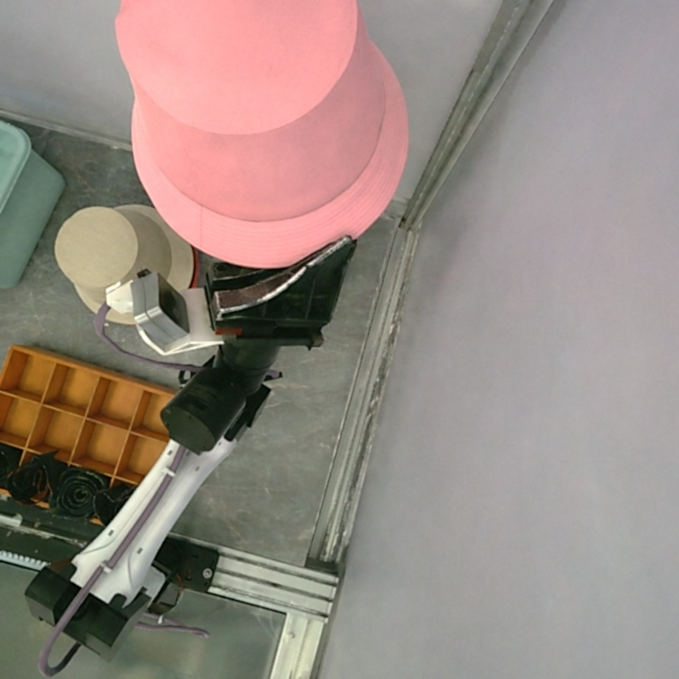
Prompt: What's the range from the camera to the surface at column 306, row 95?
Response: 22.2 cm

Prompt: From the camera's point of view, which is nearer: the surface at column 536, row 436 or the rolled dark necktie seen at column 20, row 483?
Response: The surface at column 536, row 436

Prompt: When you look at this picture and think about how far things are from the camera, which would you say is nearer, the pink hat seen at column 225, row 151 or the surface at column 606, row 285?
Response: The surface at column 606, row 285

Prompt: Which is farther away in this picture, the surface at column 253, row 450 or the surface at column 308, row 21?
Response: The surface at column 253, row 450

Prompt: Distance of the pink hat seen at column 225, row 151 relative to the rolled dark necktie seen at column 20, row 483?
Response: 81.8 cm

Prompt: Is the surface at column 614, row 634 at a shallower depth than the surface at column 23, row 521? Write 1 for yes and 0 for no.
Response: 1

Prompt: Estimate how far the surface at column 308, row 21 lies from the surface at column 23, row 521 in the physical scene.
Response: 97.6 cm

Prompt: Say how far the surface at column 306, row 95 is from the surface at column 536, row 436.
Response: 22.1 cm

